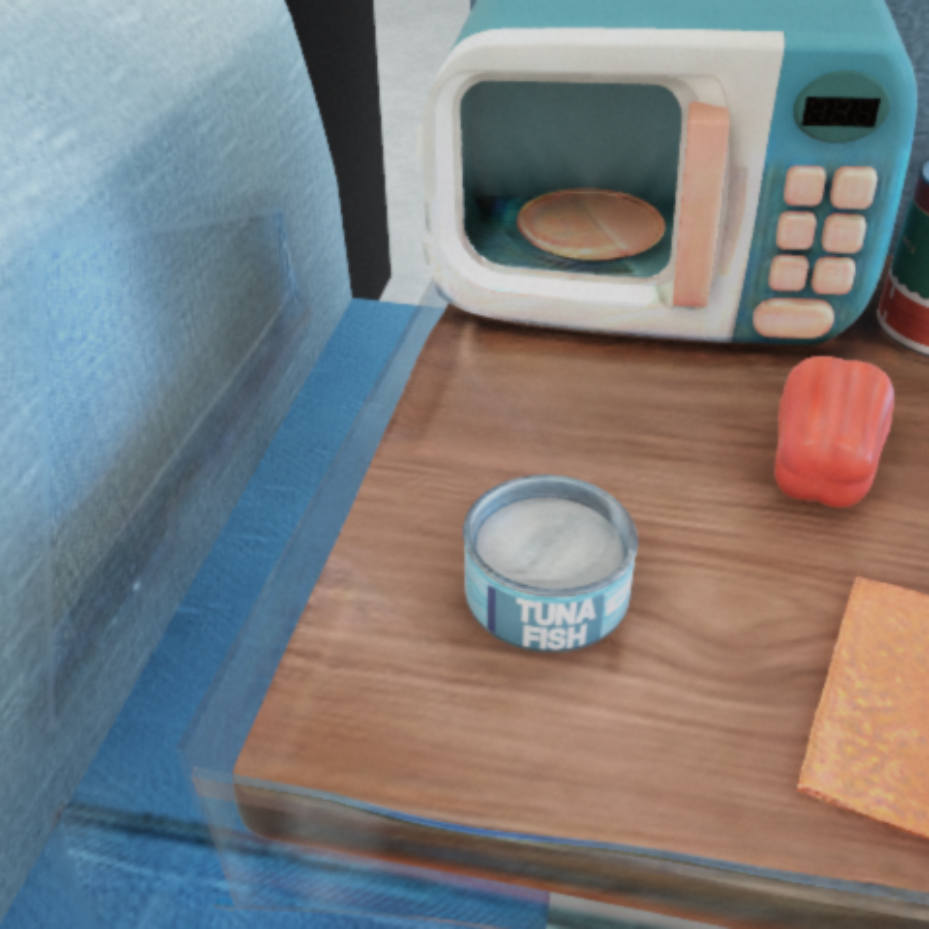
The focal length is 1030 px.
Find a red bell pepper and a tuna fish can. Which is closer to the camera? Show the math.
Red bell pepper: pixel (837, 440), depth ≈ 42.1 cm
Tuna fish can: pixel (540, 589), depth ≈ 36.3 cm
Compare the depths: 36.3 < 42.1
Answer: tuna fish can
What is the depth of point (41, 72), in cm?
55.0
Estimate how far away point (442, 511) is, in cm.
44.1
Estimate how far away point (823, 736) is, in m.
0.353
